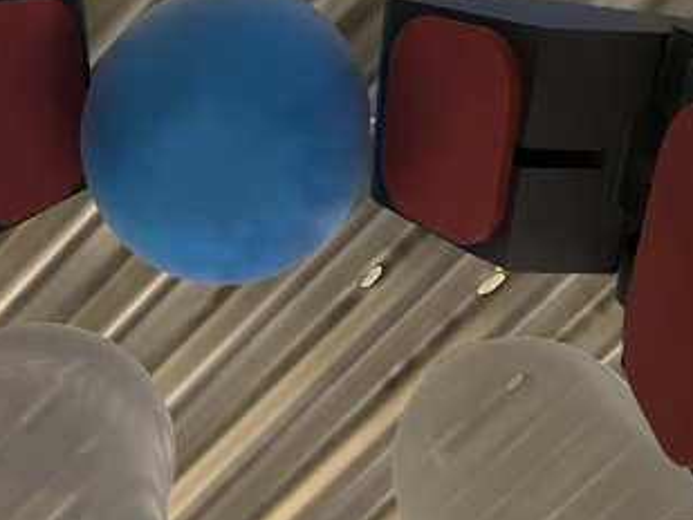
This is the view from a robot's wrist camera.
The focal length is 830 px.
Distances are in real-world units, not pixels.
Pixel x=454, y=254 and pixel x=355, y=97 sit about 7.9 centimeters from each other.
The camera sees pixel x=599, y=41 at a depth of 11.8 centimeters.
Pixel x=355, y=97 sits 13.0 centimeters from the camera.
